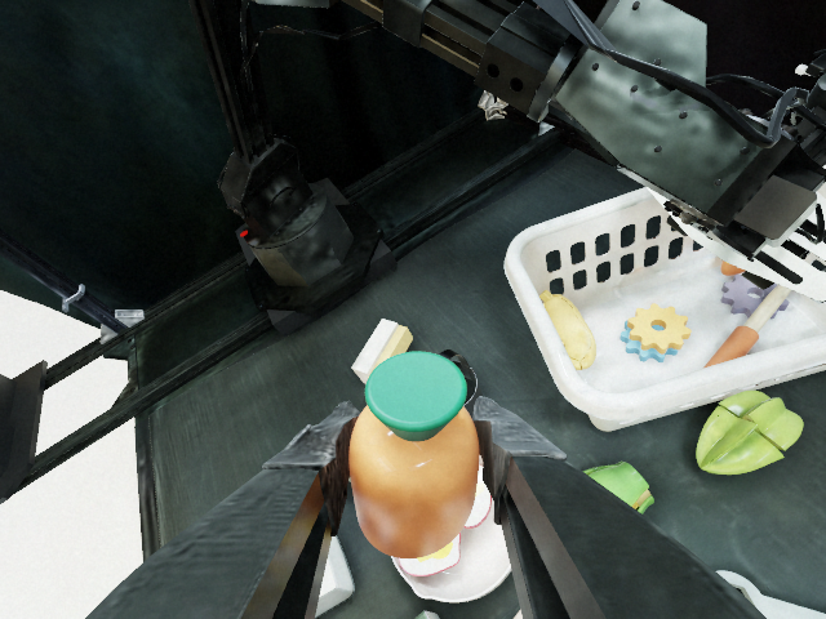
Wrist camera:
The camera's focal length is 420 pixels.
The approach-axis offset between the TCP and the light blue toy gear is 25 cm.
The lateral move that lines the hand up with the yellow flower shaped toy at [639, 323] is 22 cm to the right.
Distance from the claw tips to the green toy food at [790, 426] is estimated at 34 cm.
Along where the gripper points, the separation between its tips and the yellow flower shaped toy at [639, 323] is 25 cm.
